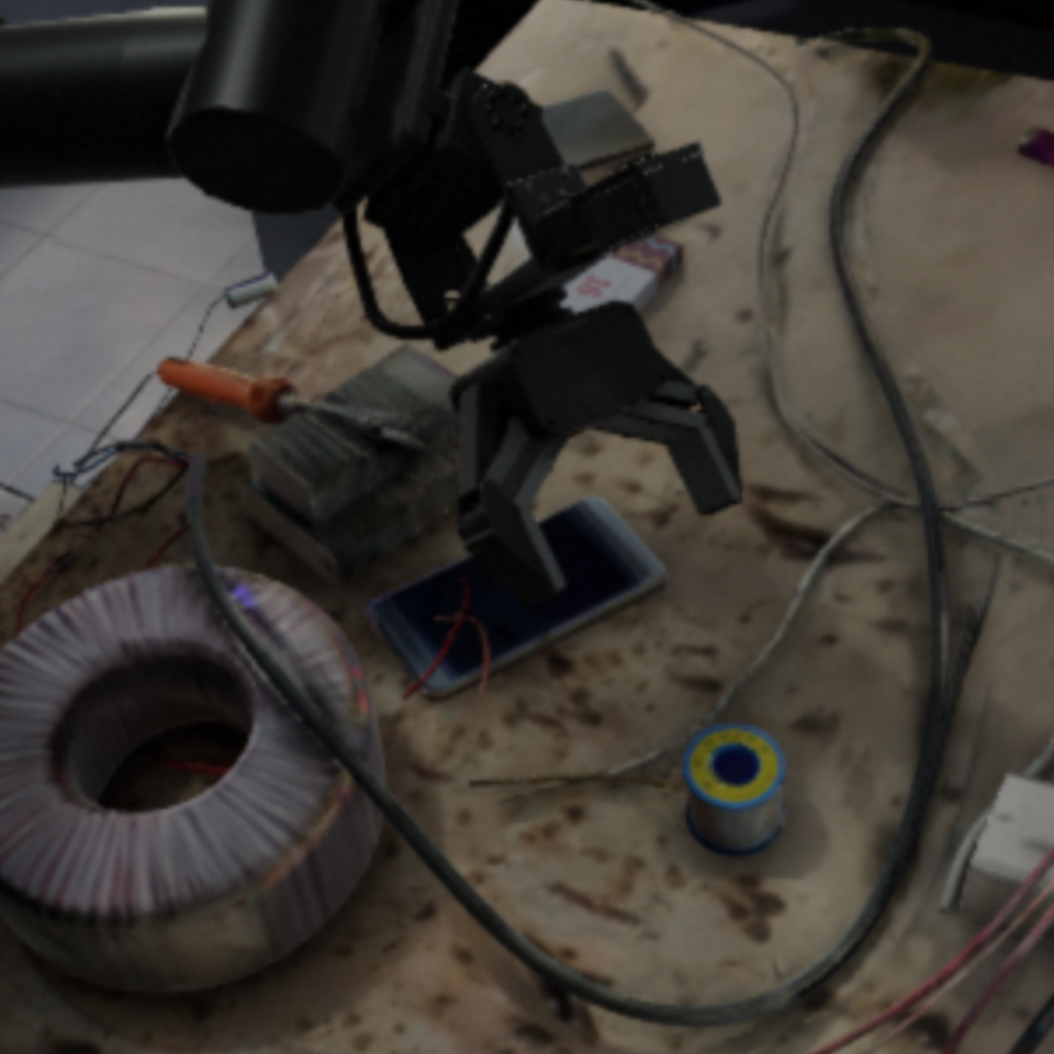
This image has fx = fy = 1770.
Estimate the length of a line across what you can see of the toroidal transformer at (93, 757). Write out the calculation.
Physical span ≈ 20.5 cm
Endpoints: (14, 640), (242, 976)
Apparent span = sqrt((242 - 14)^2 + (976 - 640)^2) = 406 px
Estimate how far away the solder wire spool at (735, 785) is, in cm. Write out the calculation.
Physical span ≈ 6.4 cm
Endpoints: (735, 725), (735, 857)
Apparent span = 857 - 725 = 132 px
Depth = focal length * physical span / apparent span = 1770 * 6.4 / 132 = 85.8 cm
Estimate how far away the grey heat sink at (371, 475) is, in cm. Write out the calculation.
Physical span ≈ 9.9 cm
Endpoints: (322, 398), (412, 539)
Apparent span = sqrt((412 - 322)^2 + (539 - 398)^2) = 167 px
Depth = focal length * physical span / apparent span = 1770 * 9.9 / 167 = 104.9 cm
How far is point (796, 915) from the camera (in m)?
0.828
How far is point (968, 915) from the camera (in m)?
0.816
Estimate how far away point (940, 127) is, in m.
1.218
